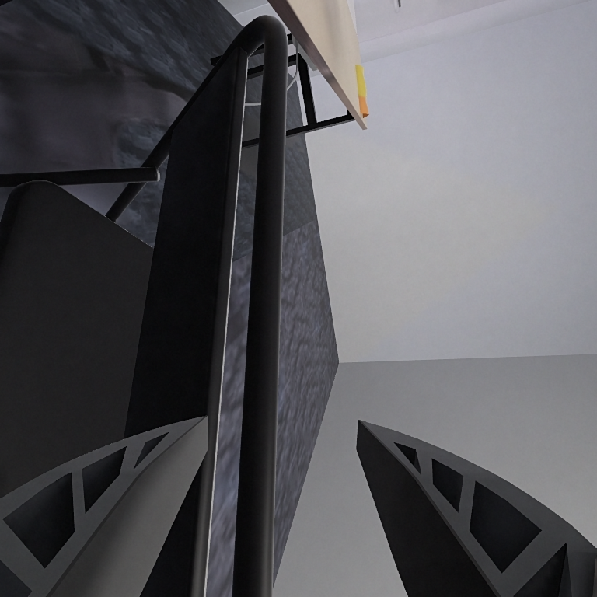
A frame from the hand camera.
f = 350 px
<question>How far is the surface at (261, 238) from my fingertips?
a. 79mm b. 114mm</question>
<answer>b.</answer>
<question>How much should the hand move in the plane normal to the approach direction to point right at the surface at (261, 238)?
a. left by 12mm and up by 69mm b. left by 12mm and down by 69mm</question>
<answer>a.</answer>
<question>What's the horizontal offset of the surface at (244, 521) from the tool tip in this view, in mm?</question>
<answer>left by 16mm</answer>
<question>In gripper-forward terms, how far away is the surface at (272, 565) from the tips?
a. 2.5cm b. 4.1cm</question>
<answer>a.</answer>
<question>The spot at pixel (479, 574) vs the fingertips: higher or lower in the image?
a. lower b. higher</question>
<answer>a.</answer>
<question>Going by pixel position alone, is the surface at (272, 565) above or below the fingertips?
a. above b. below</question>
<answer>b.</answer>
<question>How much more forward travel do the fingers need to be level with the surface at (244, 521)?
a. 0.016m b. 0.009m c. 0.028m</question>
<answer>c.</answer>
